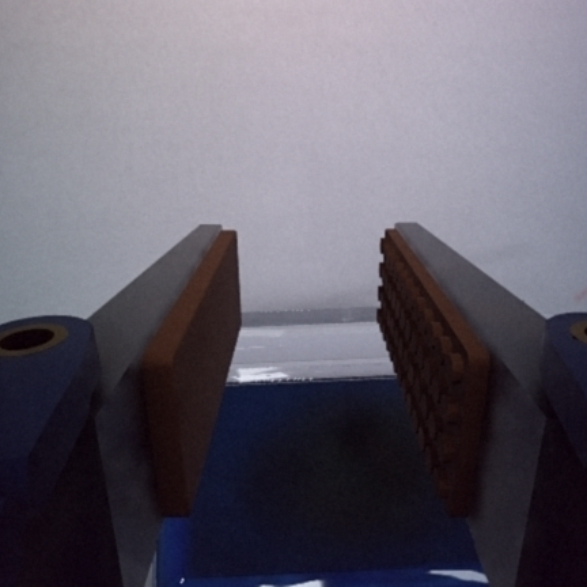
**Question:** Compute the distance between the fingertips and the surface at 261,4. Use centimeters.
**Answer:** 19.0

**Question:** To grab the surface at 544,14, do I steer left or right?
**Answer:** right

**Question:** Looking at the image, how far left or right of the fingertips is the surface at 332,508 in centimeters?
**Answer:** right 0.9

**Question:** Gripper frame: the surface at 332,508's up/down offset from the tool axis in centimeters?
**Answer:** down 8.8

**Question:** Give the along-axis distance from the fingertip plane to the surface at 332,508. Use centimeters.
**Answer:** 3.3

**Question:** Does pointing the jaws straight at the surface at 544,14 require an upward or a downward shift in the gripper camera image?
**Answer:** up

